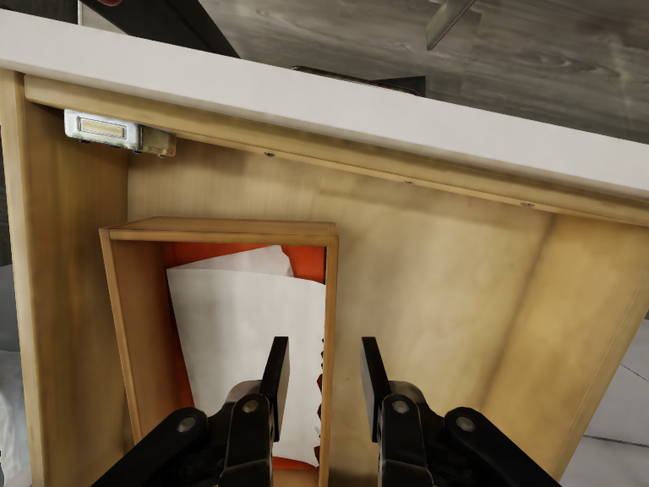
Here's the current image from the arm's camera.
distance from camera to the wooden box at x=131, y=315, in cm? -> 19.2 centimeters
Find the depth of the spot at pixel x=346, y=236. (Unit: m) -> 0.230 meters
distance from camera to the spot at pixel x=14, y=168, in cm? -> 14.5 centimeters
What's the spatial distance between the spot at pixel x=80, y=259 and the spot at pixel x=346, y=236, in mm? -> 197 millimeters
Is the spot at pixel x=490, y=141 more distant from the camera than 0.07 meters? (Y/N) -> Y
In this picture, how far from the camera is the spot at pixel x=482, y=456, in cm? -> 7.3 centimeters
